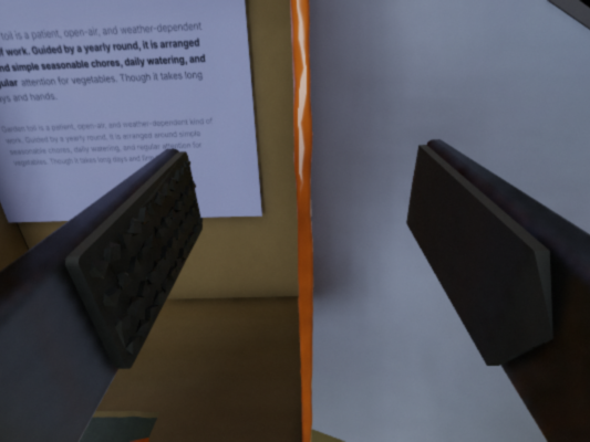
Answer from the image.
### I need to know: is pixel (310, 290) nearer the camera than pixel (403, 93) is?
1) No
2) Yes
2

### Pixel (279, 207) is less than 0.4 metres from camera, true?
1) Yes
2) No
1

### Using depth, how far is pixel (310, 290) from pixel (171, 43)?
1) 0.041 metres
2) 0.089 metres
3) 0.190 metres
3

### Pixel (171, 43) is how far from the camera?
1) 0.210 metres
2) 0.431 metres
1

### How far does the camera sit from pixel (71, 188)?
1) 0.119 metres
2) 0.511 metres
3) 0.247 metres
3

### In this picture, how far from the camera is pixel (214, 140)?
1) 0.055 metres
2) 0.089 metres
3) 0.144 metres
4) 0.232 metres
4

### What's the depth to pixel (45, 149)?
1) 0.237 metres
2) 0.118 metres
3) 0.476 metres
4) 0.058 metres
1

